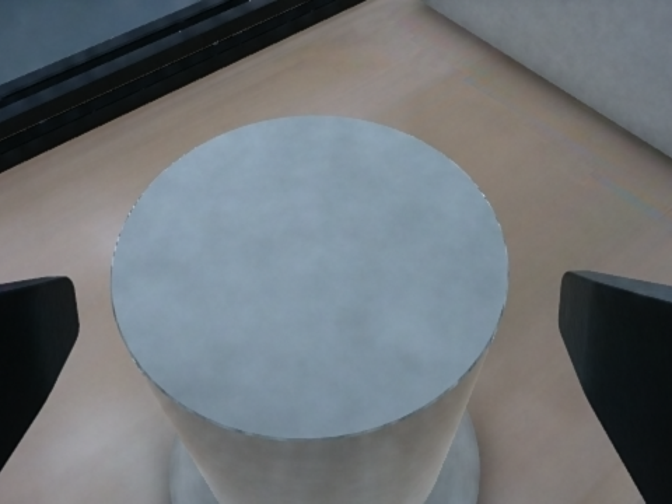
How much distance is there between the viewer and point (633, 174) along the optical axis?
223 mm

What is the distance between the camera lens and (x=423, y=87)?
0.252 meters

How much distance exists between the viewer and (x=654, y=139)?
22.6 cm

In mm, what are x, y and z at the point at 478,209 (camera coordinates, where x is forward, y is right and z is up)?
(97, 22, 7)

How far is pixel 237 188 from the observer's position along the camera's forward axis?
10.0cm

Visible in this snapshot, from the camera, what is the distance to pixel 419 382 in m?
0.080

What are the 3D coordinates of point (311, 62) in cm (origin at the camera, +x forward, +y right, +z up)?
(26.2, -1.0, 7.9)

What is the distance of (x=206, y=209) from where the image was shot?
97 mm

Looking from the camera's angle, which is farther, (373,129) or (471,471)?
(471,471)

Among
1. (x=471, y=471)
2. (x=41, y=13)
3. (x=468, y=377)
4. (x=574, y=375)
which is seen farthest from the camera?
(x=41, y=13)

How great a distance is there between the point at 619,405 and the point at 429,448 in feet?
0.093

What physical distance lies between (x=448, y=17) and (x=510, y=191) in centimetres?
9.9

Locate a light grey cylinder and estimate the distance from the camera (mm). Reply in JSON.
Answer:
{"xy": [352, 269], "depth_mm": 90}

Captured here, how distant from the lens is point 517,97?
248 millimetres

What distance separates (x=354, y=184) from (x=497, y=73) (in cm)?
18.0

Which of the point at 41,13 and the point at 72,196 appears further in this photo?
the point at 41,13

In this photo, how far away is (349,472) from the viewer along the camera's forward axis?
0.087 metres

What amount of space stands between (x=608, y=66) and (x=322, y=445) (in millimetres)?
200
